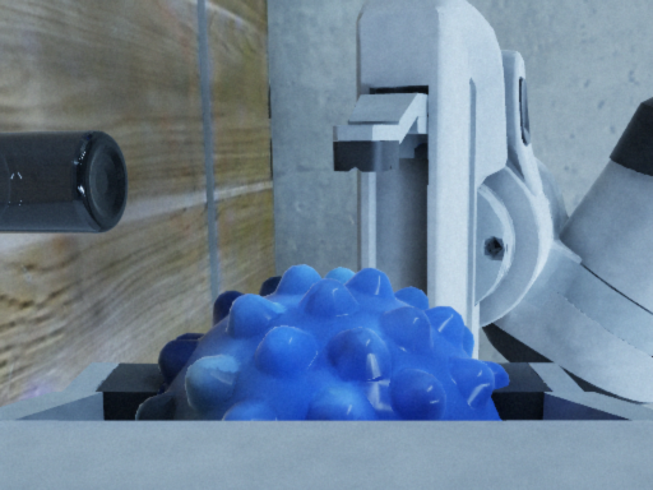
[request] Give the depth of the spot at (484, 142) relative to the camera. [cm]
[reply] Roughly 32.1 centimeters
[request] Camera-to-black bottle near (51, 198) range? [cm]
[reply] Roughly 31.7 centimeters
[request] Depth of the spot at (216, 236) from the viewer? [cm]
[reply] Roughly 71.1 centimeters
